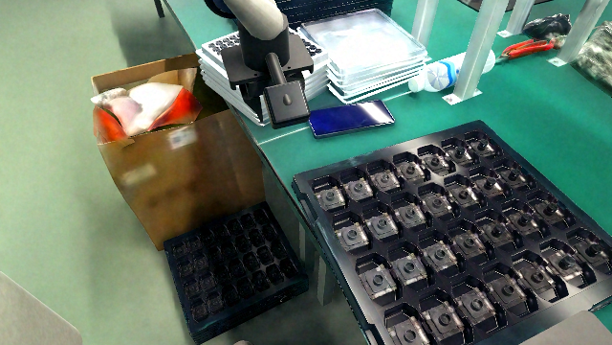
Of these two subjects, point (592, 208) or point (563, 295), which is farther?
point (592, 208)

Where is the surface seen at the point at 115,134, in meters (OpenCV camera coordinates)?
(-0.533, -0.106, 1.022)

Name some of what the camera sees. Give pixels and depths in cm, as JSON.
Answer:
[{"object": "dark blue phone", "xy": [355, 112], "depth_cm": 75.7}]

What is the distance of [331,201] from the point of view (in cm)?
60.1

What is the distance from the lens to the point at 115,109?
108.4 centimetres

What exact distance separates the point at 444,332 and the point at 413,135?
38.3 centimetres

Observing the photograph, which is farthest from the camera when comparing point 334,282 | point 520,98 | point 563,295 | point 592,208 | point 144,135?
point 334,282

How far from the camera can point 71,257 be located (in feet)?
4.520

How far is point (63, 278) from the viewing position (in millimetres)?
1321

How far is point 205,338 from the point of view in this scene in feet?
3.815

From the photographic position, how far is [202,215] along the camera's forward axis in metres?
1.376

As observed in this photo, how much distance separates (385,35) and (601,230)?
0.561 meters

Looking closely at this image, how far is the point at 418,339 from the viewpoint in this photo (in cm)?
45.7

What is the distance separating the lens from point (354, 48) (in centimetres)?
80.7

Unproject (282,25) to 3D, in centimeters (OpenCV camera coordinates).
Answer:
(-2.5, -15.6, 38.9)

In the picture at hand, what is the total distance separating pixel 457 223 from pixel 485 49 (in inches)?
14.63

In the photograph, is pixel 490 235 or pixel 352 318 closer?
pixel 490 235

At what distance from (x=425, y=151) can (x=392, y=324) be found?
1.101 ft
